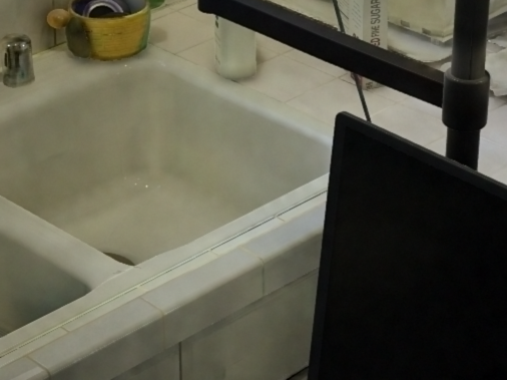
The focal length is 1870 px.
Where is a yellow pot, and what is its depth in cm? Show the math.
Location: (103, 41)
Edge pixels: (50, 25), (150, 25)
Size in pixels = 150 − 50 = 100 px
True size ≈ 14.2 cm
Depth = focal length × true size ÷ size in pixels = 1870 × 14.2 ÷ 100 = 265.5 cm
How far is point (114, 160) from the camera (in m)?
2.709
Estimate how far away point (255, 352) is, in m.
2.278
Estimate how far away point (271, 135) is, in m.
2.564
